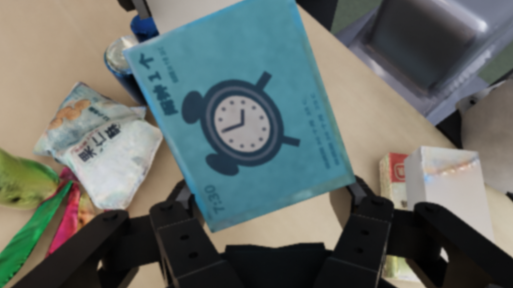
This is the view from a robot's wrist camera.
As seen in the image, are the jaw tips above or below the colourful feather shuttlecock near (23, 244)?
Above.
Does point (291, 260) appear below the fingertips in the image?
Yes.
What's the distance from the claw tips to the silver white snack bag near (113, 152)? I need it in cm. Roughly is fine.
26 cm.
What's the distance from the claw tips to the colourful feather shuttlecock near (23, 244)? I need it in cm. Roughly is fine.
32 cm.
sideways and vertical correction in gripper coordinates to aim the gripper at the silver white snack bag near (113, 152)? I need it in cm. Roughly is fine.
Left by 18 cm; down by 4 cm.
